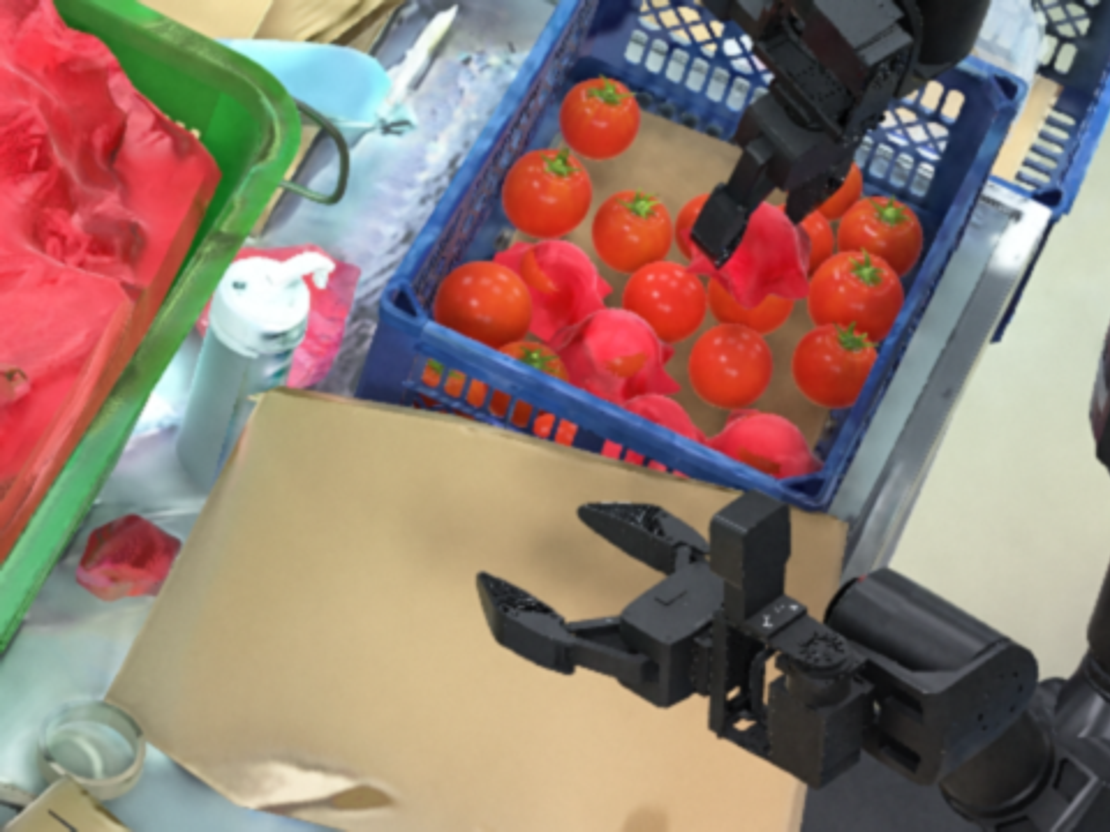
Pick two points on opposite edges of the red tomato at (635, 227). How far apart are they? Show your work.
Actual size ≈ 6.0 cm
Opposite edges: (594, 247), (667, 213)
Size in pixels = √((667 - 594)² + (247 - 213)²) = 81 px
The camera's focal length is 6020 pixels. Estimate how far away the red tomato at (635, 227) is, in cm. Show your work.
Depth = focal length · actual size / size in pixels = 6020 · 6.0 / 81 = 445.9 cm
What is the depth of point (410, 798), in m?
4.077
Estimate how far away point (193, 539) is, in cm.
410.0
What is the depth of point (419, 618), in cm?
410.3
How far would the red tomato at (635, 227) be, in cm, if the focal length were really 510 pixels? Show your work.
Depth = focal length · actual size / size in pixels = 510 · 6.0 / 81 = 37.8 cm
